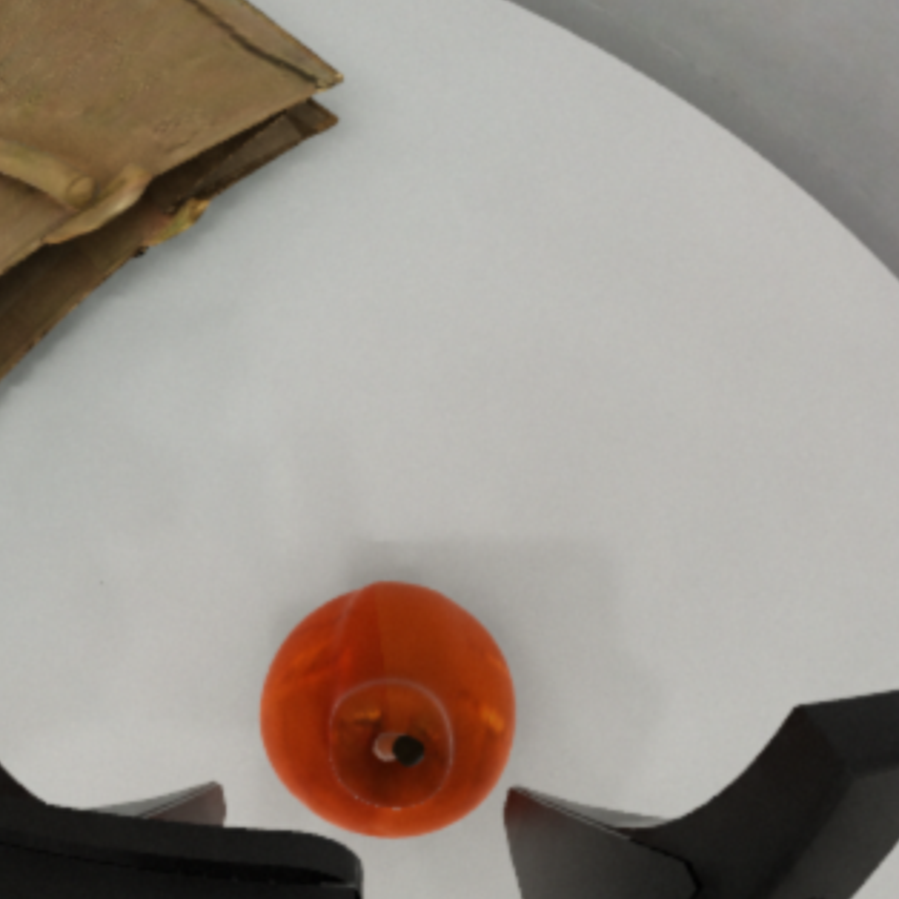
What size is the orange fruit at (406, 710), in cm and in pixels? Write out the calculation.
True size ≈ 7.5 cm
Edge pixels: (261, 710), (514, 710)
Size in the image = 514 - 261 = 253 px
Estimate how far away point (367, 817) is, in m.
0.17
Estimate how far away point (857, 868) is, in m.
0.05
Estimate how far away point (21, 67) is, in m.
0.21
